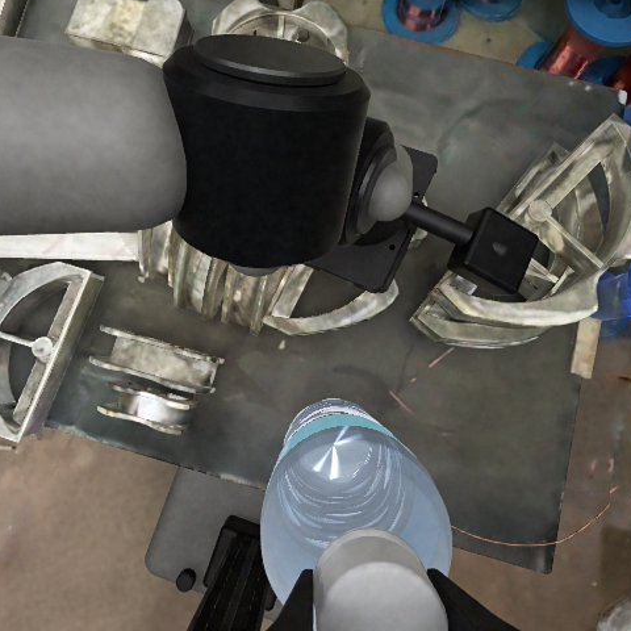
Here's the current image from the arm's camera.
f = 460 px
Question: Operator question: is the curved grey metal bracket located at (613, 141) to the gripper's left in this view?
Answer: no

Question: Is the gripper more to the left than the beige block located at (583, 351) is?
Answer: yes

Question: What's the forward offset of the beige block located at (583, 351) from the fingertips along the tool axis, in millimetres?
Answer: 259 millimetres

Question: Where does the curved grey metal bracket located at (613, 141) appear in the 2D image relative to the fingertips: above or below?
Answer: above

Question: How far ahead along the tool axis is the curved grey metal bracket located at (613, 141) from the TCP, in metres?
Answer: 0.228 metres

